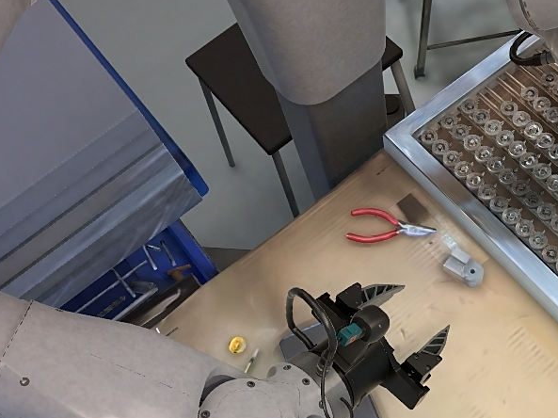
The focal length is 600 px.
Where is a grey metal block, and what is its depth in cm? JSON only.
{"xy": [470, 277], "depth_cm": 71.0}
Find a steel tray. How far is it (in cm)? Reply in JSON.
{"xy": [491, 74], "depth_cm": 78.8}
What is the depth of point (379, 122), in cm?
86.1
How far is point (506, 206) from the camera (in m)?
0.730
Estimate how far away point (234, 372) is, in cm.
49.3
